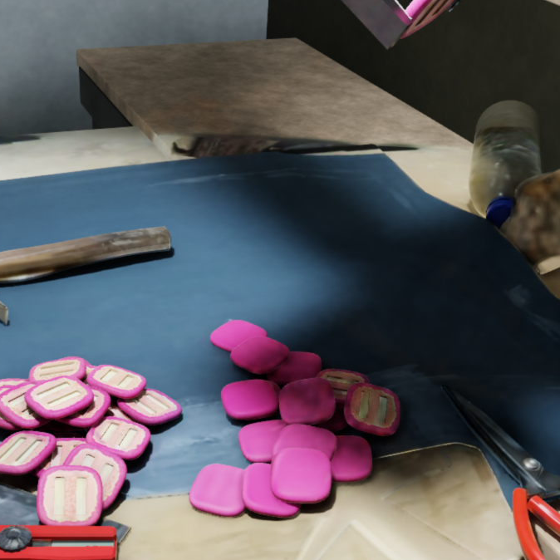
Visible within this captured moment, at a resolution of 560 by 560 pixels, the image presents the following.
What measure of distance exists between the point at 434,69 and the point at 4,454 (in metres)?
1.009

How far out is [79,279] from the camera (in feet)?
2.803

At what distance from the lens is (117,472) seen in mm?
599

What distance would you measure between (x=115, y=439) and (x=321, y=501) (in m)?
0.143

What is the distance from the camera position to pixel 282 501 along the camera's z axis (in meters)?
0.594

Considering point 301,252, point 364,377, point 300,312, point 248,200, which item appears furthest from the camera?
point 248,200

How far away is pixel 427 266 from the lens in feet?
2.901

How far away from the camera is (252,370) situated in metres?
0.712

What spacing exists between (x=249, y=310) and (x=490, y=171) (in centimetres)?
32.9

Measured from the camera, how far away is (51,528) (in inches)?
21.82

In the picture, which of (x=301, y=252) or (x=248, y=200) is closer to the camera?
(x=301, y=252)

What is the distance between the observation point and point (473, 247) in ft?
2.966

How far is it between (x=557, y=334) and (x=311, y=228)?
0.921 feet

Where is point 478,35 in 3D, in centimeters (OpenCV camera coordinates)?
(27.3, -33.6, 132.3)

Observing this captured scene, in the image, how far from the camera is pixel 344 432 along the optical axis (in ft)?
2.170

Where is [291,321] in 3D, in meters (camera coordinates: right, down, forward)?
(0.009, 0.034, 0.790)

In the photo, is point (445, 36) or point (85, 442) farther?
point (445, 36)

